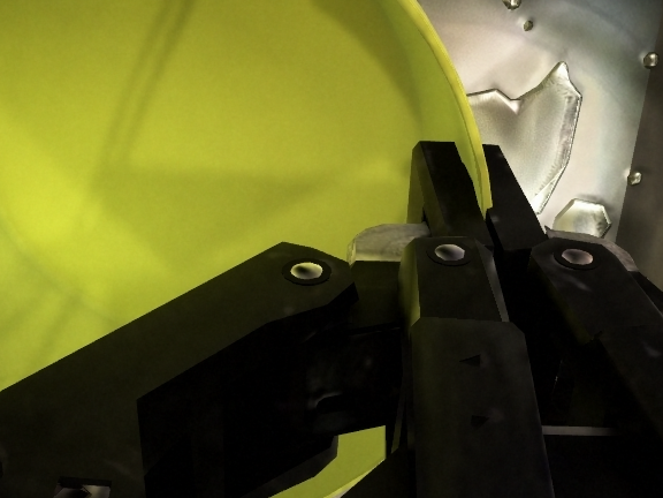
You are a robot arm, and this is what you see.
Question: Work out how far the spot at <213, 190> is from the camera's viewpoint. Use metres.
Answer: 0.201 metres.

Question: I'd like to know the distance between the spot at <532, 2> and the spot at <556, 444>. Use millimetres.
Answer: 241 millimetres.

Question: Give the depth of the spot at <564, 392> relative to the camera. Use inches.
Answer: 5.1 inches.

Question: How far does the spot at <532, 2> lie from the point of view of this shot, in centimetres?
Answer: 31.8 centimetres.

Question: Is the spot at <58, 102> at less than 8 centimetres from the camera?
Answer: No.

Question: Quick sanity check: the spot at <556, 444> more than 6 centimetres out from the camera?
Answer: Yes.

